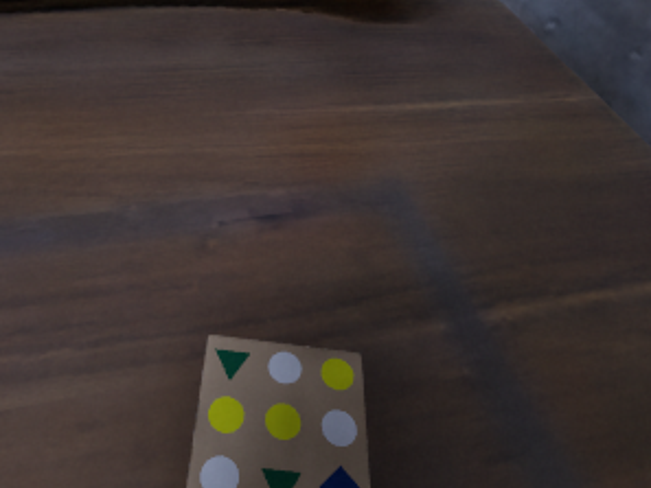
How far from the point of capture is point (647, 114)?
0.432m

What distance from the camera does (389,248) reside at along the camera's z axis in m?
0.301

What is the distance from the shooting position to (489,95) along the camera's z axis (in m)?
0.424

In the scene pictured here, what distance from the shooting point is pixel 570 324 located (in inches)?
11.79

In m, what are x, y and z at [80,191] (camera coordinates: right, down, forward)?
(-0.141, -0.030, 0.270)

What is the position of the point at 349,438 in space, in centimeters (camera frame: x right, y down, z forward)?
(0.5, 6.3, 17.0)

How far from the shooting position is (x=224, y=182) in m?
0.300

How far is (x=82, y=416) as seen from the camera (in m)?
0.202

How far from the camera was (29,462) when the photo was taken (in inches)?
7.35

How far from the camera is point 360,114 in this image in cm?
37.1

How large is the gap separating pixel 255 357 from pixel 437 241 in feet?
0.544

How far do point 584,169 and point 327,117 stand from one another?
0.184 m

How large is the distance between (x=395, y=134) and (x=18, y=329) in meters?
0.266
